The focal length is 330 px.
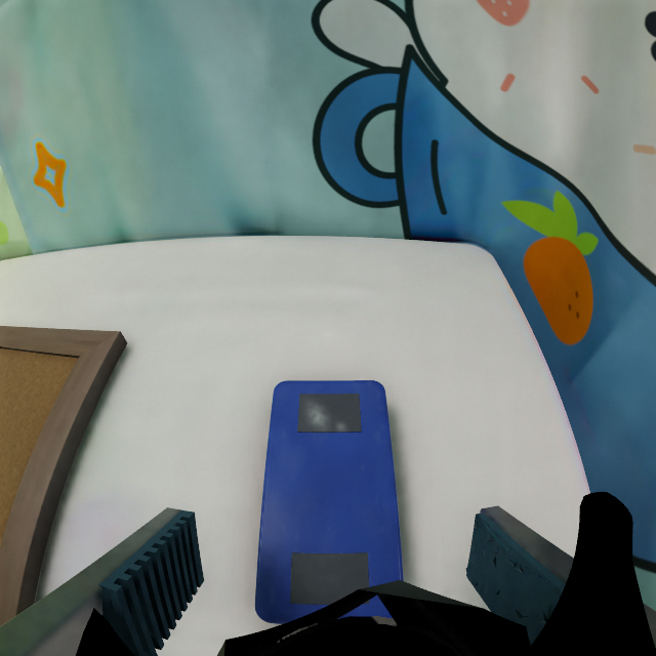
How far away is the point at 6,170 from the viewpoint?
0.239 meters

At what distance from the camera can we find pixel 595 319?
188 mm

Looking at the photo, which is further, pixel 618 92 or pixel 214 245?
pixel 214 245

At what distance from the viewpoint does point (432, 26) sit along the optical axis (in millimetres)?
172

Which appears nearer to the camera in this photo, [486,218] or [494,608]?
[494,608]

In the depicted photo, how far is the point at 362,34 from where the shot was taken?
183 millimetres

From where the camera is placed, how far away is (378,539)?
0.106m

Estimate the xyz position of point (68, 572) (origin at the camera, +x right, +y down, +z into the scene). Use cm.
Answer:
(-13.2, 12.4, 9.7)

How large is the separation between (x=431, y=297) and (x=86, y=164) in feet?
1.185

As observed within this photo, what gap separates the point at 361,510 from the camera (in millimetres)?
115

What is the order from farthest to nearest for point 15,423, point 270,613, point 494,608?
point 15,423, point 270,613, point 494,608

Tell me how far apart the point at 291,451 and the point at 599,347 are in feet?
0.724

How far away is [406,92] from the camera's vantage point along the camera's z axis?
219mm

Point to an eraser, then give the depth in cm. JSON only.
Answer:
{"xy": [342, 479], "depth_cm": 12.4}

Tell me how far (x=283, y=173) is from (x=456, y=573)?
0.970ft

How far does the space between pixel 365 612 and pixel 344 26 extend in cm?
34.3

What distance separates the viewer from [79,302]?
0.796 ft

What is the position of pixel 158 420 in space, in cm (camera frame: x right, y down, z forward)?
(-9.7, 5.3, 16.6)
